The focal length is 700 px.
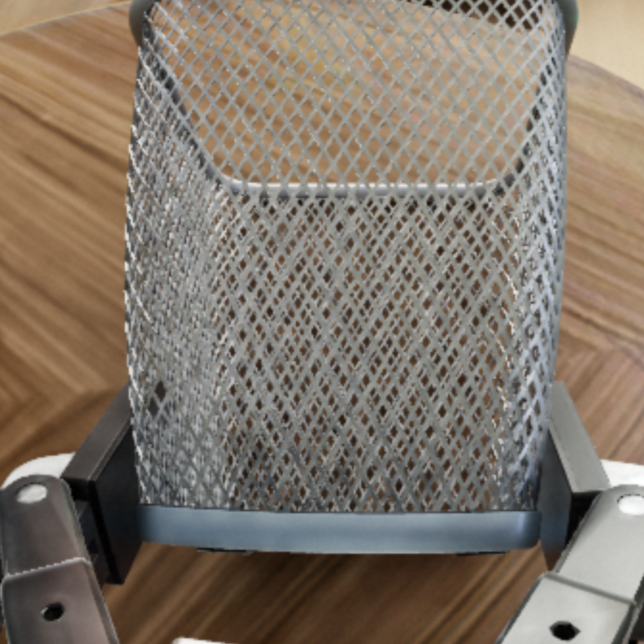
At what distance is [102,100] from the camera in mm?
248

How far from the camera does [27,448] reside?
0.190 metres

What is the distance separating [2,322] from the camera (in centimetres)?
20.9

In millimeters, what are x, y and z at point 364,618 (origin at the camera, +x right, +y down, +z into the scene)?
(9, 73, 162)

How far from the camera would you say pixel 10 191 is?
0.764ft

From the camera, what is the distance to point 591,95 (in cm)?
22.8

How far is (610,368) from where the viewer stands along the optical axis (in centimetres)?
18.3

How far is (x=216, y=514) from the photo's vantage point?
10.8cm

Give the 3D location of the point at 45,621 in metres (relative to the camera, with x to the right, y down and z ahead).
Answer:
(-0.030, 0.032, 0.067)

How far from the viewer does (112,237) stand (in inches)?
8.62

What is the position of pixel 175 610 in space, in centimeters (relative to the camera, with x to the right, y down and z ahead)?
(-3.8, 7.4, 16.7)

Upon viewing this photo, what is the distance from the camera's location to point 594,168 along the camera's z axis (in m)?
0.214
